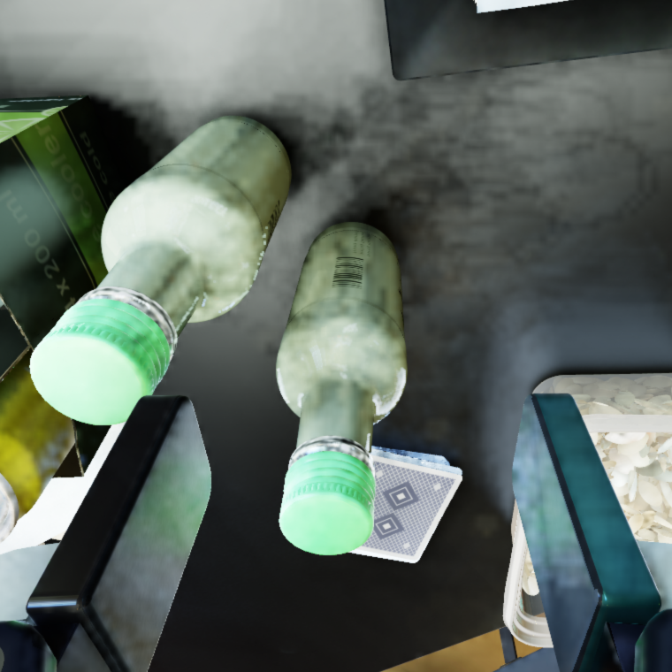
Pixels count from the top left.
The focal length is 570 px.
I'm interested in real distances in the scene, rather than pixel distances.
Next, the distance between point 110,585 and point 125,628.
Answer: The distance is about 0.7cm.
Point 149,350 is how far from the camera?
Answer: It's about 13.2cm away.
Next, the distance between point 161,209 and point 149,350.
Answer: 5.4cm or so.
Estimate the distance between the camera and point 125,628.
Answer: It's roughly 6.8cm from the lens.
Which has more distance from the camera: point 161,209 or point 85,629?
Answer: Point 161,209 is more distant.
So how far away from us is point 93,272 in this picture?
Answer: Close to 23.7cm.
camera to point 241,266 distance pls
Answer: Roughly 17.9cm from the viewpoint.
